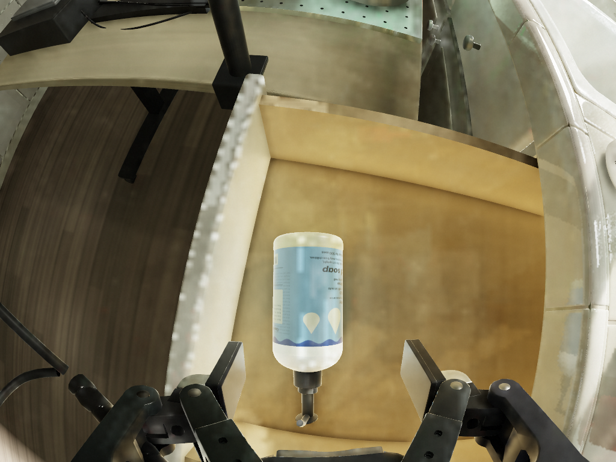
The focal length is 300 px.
Input: If I'm looking through this camera, how far away is the surface at column 524, row 212? Report lengths in metres. Number only.
Output: 0.336
Input: If I'm looking through this camera, how far away is the hand soap bottle seen at column 316, row 273? Report lengths in metres. Number only.
Output: 0.251
Input: If I'm looking through this camera, how far away is the surface at column 237, row 323? Report lengths in metres. Number only.
Output: 0.301
